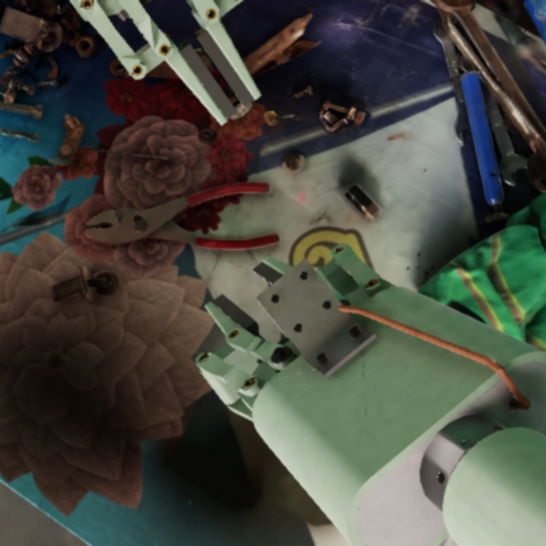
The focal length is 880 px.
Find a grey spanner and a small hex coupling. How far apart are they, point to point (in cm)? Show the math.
Grey spanner: pixel (508, 161), depth ≈ 74.5 cm
Small hex coupling: pixel (360, 200), depth ≈ 73.9 cm
Gap across the image ≈ 13.1 cm
Depth gap = 74.5 − 73.9 = 0.6 cm
Straight-line distance = √(gap across the image² + depth gap²) = √(13.1² + 0.6²) = 13.1 cm
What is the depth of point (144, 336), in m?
0.742
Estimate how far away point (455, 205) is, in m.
0.745
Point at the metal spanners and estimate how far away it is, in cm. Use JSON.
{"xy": [532, 164], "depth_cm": 73.6}
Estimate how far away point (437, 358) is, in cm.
33.1
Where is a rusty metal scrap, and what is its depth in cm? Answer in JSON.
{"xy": [262, 56], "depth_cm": 78.3}
